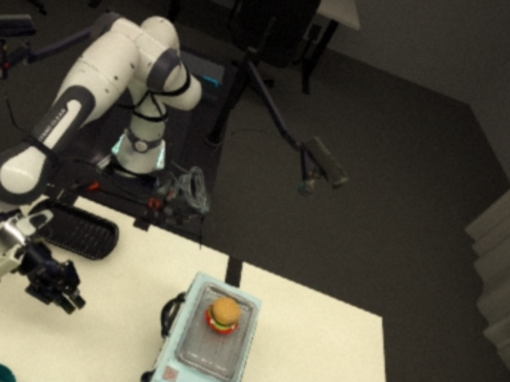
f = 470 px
- What does the toy hamburger measure across?
- about 81 mm
- Measure the grey metal baking tray at [220, 350] to the toy hamburger at [225, 320], straight line.
- about 74 mm
